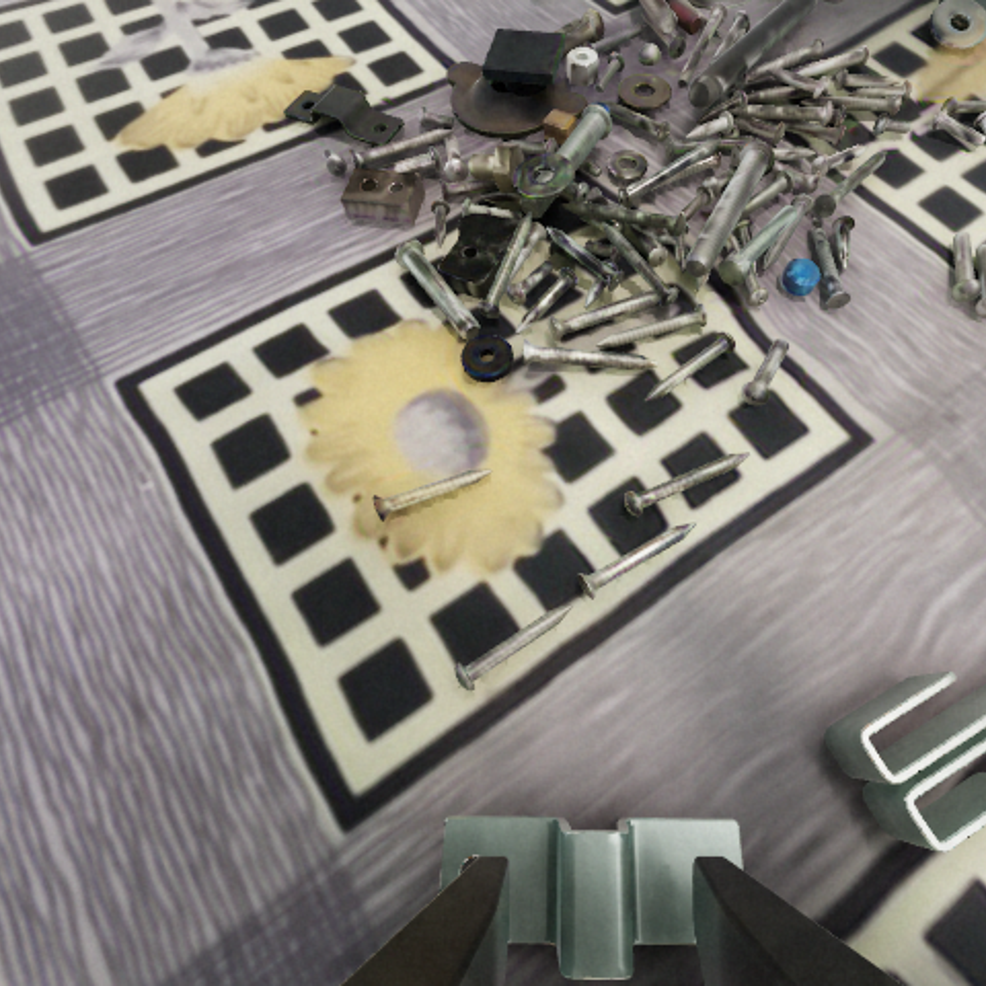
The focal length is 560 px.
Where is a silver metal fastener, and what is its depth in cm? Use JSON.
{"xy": [409, 257], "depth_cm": 13.7}
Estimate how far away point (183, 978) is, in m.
0.087
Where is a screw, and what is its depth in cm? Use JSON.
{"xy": [867, 167], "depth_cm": 15.4}
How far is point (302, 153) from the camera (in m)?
0.163
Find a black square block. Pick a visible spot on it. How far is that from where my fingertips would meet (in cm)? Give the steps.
Where the fingertips would meet: at (600, 897), depth: about 7.7 cm
Black square block: at (522, 54), depth: about 15.4 cm
Ahead = object depth - fingertip depth = 15.4 - 7.7 = 7.7 cm
Right of the fingertips: about -1.6 cm
Down from the fingertips: about -17.6 cm
Distance = sqrt(ahead^2 + right^2 + down^2) = sqrt(7.7^2 + (-1.6)^2 + (-17.6)^2) = 19.3 cm
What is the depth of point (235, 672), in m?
0.104
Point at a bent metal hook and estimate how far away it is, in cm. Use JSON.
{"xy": [896, 761], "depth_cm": 9.1}
